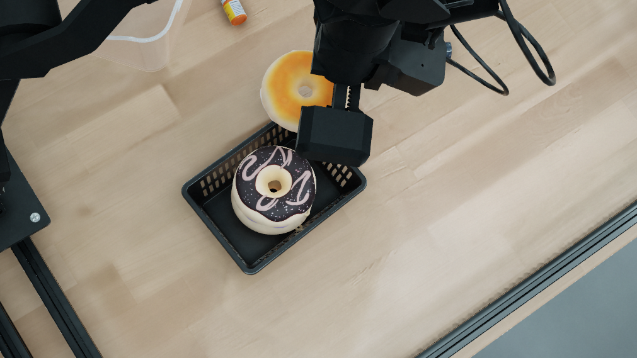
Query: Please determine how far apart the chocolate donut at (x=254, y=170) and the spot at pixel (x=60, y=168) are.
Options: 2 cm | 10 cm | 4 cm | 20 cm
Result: 20 cm
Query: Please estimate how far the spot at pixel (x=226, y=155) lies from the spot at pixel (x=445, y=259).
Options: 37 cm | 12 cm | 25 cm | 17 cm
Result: 25 cm
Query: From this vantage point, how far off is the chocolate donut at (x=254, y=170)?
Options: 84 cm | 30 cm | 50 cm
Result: 84 cm
